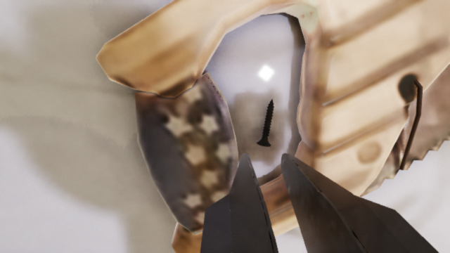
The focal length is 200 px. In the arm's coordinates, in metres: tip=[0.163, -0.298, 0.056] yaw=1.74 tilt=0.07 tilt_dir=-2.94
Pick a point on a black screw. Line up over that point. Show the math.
Black screw: at (266, 143)
Spot straight below the gripper: (252, 128)
Error right in the picture ~ 0.006 m
Error up in the picture ~ -0.005 m
Picture right, in the arm's axes = (cos(yaw), sin(yaw)) = (cos(1.74), sin(1.74)) = (-0.168, 0.986)
Picture up, in the arm's axes = (-sin(yaw), cos(yaw)) = (-0.986, -0.168)
Move = error right * picture right + error up * picture up = 0.006 * (-0.168, 0.986) + (-0.005) * (-0.986, -0.168) = (0.004, 0.007) m
New position = tip + move = (0.163, -0.298) + (0.004, 0.007) = (0.167, -0.291) m
Distance to move = sqrt(0.004**2 + 0.007**2) = 0.008 m
Lined up to begin with (within 0.02 m)? 0.008 < 0.02, so yes
